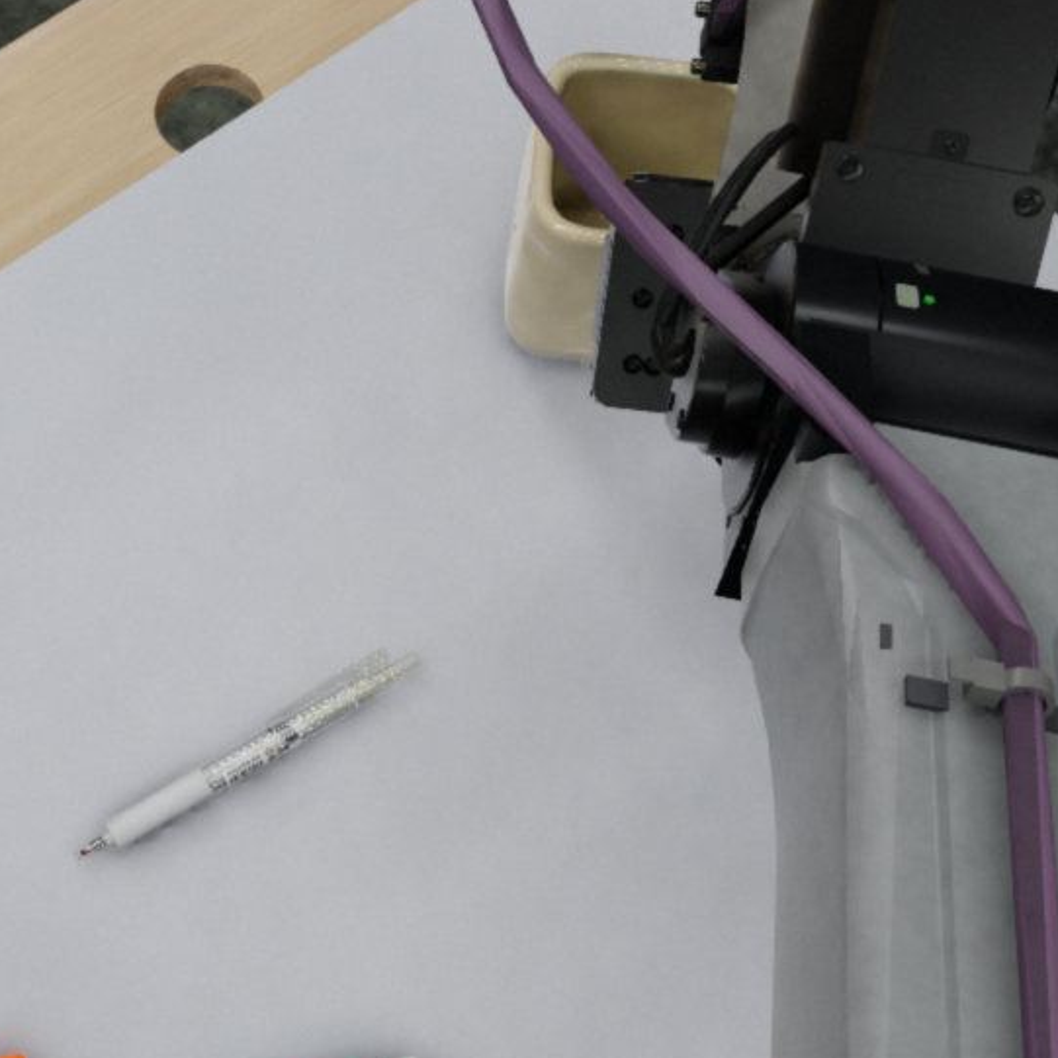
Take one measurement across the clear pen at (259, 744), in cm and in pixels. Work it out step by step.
Real size ≈ 12.2 cm
Opposite edges: (113, 836), (392, 662)
Size in the image = √((392 − 113)² + (836 − 662)²) = 329 px
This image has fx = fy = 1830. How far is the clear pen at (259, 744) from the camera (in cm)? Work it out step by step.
Depth = focal length × real size / size in the image = 1830 × 12.2 / 329 = 67.9 cm
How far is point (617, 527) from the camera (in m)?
0.727
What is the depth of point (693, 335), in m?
0.371
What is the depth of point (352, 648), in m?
0.708
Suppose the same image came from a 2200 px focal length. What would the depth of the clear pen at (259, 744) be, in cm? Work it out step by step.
Depth = focal length × real size / size in the image = 2200 × 12.2 / 329 = 81.6 cm
